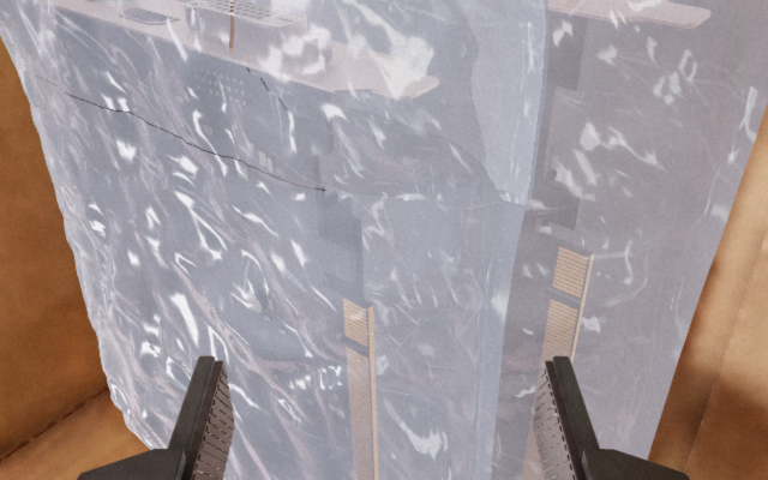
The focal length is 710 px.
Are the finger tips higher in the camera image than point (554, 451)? Yes.
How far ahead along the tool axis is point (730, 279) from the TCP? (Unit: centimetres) Approx. 0.5cm.
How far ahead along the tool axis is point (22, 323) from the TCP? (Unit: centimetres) Approx. 6.6cm.
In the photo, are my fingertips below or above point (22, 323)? The fingertips appear below point (22, 323) in the photo.
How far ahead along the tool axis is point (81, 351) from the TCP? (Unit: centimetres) Approx. 7.8cm.
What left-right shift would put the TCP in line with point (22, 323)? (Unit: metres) Something like 0.116m left.
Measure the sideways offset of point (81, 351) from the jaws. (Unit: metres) I'd say 0.106m left.
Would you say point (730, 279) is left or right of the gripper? Right.
